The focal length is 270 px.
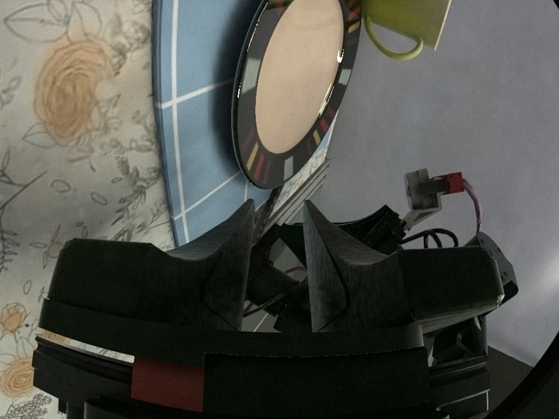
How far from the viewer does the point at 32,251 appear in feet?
0.29

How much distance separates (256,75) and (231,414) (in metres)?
0.17

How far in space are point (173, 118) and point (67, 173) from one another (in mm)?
61

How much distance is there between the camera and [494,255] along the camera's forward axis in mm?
195

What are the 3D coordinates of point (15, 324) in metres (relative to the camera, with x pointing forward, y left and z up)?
(0.085, 0.137, -0.060)

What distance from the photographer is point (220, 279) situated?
0.08 metres

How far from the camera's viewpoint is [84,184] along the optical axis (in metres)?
0.11

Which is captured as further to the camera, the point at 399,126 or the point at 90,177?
the point at 399,126

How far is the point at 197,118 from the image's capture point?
0.485 ft

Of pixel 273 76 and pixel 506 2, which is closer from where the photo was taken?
pixel 273 76

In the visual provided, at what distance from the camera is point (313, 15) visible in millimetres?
183

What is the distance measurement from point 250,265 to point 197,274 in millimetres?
308

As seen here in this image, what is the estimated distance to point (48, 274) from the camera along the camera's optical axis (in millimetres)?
101

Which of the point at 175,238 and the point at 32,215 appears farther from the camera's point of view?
the point at 175,238

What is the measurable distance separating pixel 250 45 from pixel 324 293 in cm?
12.4

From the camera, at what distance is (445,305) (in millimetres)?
31

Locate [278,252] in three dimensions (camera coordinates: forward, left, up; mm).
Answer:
(448, 1, -71)
